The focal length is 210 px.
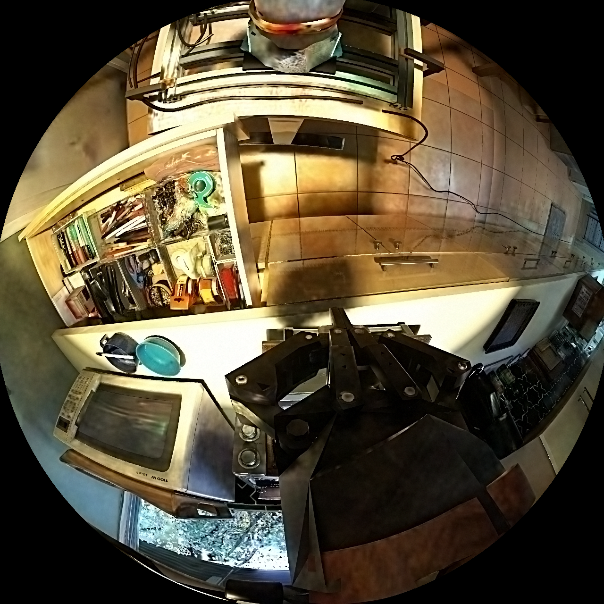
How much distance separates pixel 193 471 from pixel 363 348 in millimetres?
489

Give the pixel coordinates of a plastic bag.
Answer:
(184,162)

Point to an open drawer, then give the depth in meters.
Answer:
(108, 180), 0.275 meters

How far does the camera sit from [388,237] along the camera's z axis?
759 millimetres

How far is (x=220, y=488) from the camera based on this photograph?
41.2 centimetres

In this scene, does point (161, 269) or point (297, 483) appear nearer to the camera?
point (297, 483)

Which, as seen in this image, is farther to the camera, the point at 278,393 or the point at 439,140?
the point at 439,140

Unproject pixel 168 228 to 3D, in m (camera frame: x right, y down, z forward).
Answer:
(-0.315, -0.174, 0.413)

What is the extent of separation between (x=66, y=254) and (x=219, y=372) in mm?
672

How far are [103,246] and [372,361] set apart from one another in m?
0.715

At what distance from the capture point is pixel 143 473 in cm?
25.1

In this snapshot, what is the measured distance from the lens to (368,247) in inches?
26.78

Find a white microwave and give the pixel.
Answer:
[163, 438]

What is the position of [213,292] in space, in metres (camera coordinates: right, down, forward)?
(-0.229, -0.025, 0.521)

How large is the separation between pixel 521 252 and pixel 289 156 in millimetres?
1395

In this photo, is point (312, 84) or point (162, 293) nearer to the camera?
point (312, 84)

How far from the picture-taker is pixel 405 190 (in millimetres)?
1112

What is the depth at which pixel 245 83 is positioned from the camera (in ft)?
0.778

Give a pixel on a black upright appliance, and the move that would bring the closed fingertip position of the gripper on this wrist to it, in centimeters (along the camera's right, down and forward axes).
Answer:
[484,393], offset (76.9, 38.4, 44.9)

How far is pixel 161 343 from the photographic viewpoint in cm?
37.7

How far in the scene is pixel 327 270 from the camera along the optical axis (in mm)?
551
